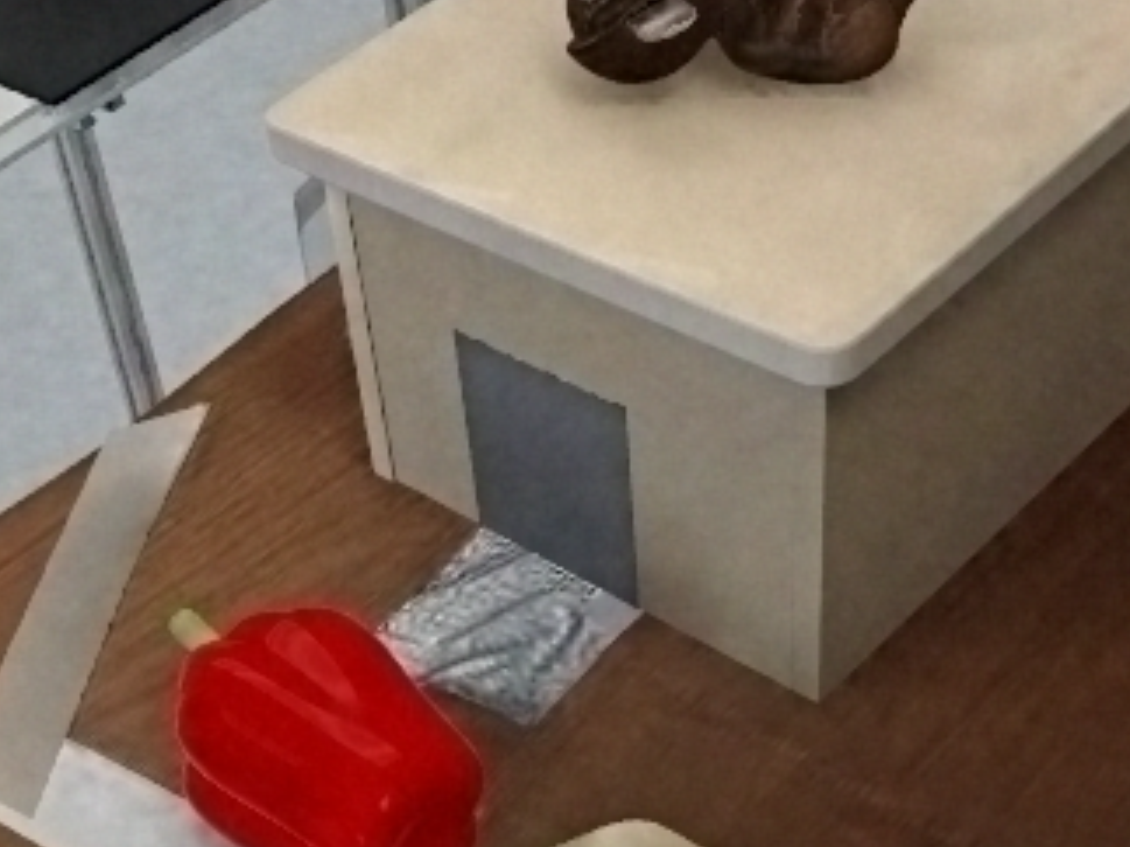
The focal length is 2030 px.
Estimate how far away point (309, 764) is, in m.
0.388
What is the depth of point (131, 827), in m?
0.436
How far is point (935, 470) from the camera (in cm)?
42.1
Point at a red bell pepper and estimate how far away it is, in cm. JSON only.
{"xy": [292, 726], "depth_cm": 39.1}
